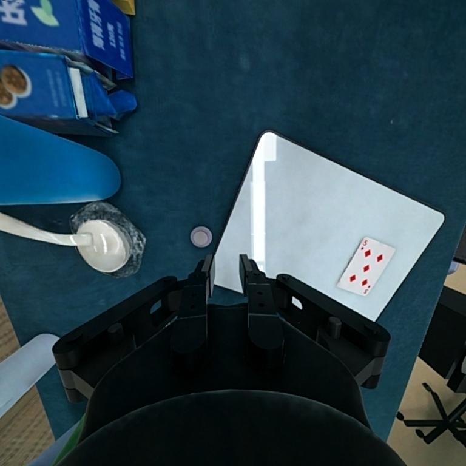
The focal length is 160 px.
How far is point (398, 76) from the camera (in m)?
0.201
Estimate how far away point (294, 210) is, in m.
0.230
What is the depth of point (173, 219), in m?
0.231
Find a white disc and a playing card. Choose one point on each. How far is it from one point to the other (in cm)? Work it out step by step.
White disc: pixel (204, 239), depth ≈ 22.8 cm
Playing card: pixel (363, 273), depth ≈ 25.5 cm
Offset in the image plane ≈ 25.0 cm
Depth offset = 25.5 - 22.8 = 2.7 cm
Total distance = √(offset in the image plane² + depth offset²) = √(25.0² + 2.7²) = 25.1 cm
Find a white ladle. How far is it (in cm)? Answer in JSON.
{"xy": [110, 255], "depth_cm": 23.0}
